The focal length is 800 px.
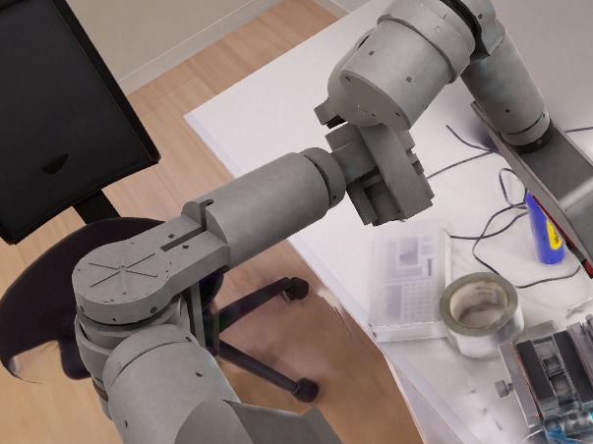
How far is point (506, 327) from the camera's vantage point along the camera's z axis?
1.020 meters

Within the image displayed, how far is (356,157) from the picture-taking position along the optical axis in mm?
804

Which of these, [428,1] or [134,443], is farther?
[134,443]

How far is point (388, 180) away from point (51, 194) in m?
1.541

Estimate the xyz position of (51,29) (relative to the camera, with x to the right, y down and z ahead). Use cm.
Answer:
(-58.0, -45.6, 189.7)

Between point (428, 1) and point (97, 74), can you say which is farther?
point (97, 74)

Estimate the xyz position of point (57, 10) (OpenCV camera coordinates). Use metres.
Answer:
(-0.560, -0.497, 1.875)

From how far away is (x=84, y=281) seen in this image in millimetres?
668

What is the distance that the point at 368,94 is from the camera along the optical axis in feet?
1.857

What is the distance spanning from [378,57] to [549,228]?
592 mm

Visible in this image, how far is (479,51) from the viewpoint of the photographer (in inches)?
23.62

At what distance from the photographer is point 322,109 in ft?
2.712

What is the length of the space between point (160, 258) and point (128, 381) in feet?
0.374

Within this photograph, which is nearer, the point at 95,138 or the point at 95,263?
the point at 95,263

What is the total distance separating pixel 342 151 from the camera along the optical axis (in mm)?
801

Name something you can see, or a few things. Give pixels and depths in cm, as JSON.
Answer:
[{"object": "clear parts box", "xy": [423, 257], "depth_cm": 114.9}, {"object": "grey phone fixture", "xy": [583, 394], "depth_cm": 91.2}, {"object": "tape roll", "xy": [459, 296], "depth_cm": 108.9}]

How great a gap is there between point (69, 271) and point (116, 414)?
4.906 feet

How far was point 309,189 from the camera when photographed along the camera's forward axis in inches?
29.74
